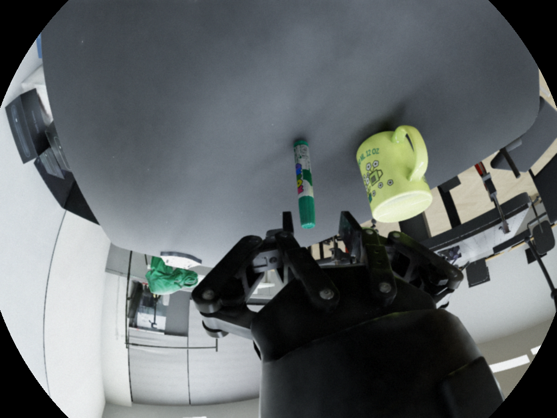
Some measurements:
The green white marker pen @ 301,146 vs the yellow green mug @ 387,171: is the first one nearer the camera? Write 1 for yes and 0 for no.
0
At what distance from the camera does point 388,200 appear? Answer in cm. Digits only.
20.3
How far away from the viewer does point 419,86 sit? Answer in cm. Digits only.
16.5
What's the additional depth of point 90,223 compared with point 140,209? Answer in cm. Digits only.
81.1
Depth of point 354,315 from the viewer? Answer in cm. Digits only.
6.7
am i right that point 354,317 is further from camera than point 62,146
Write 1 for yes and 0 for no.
0
